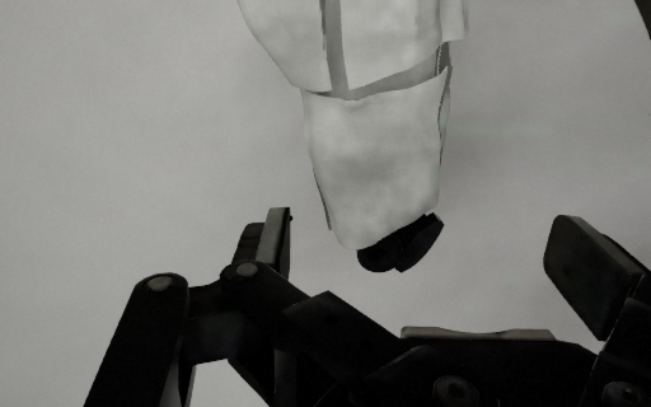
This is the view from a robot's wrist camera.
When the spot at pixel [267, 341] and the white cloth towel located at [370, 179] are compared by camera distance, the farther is the white cloth towel located at [370, 179].
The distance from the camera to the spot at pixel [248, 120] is 49 cm.
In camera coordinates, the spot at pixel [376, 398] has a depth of 7 cm.
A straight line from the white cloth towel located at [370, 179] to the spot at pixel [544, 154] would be 35 cm long.
